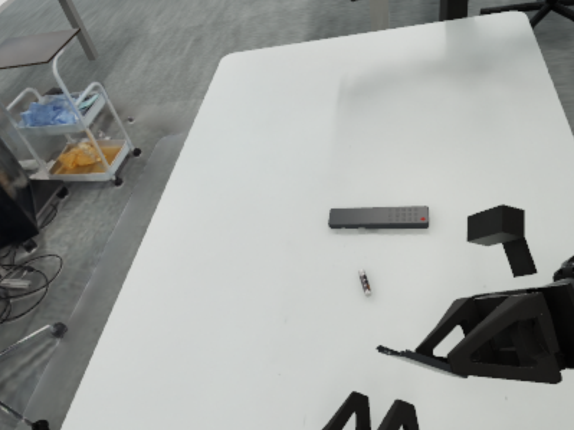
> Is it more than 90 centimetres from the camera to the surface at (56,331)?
Yes.
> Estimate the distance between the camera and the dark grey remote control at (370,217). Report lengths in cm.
The distance from the camera to the dark grey remote control at (370,217) is 79.7 centimetres.
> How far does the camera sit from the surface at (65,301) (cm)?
From where the picture was taken, the surface at (65,301) is about 192.0 centimetres away.
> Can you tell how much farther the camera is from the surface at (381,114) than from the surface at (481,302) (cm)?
Seen from the camera, the surface at (381,114) lies further off than the surface at (481,302) by about 56.2 centimetres.
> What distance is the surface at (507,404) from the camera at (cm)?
The surface at (507,404) lies at roughly 57.6 centimetres from the camera.
